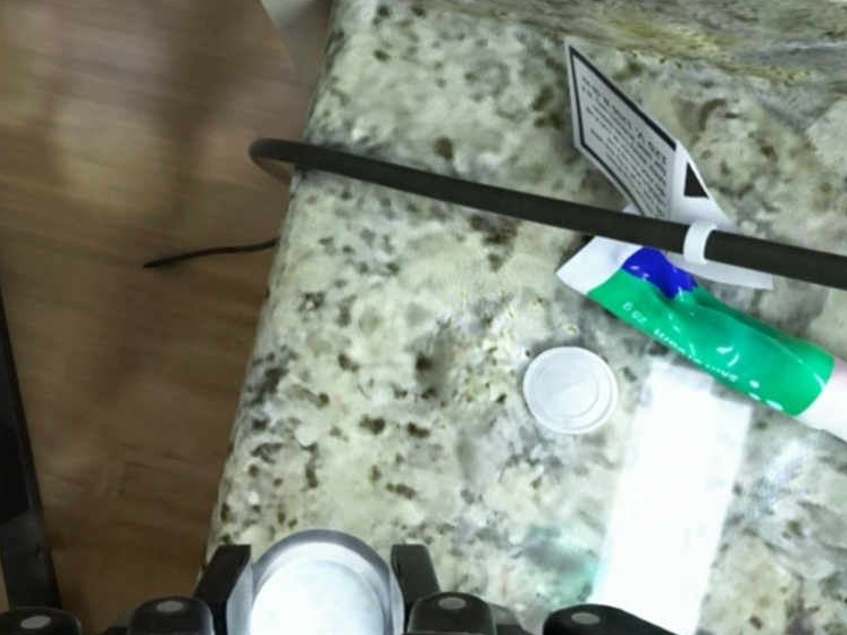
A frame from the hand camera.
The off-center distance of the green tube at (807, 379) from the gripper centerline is 0.156 metres to the right.
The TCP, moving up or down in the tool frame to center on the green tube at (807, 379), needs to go 0.031 metres up.
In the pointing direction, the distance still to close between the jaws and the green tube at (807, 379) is 0.115 metres.
